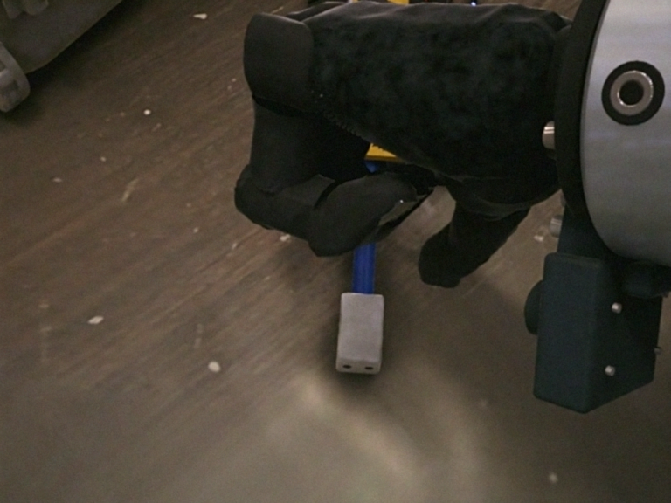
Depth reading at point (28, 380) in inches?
13.6
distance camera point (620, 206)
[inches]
6.4
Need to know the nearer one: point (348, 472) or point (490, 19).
point (490, 19)
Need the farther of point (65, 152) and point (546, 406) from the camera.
point (65, 152)
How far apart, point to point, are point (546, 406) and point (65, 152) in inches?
11.2
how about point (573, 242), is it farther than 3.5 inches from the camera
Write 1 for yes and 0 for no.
1
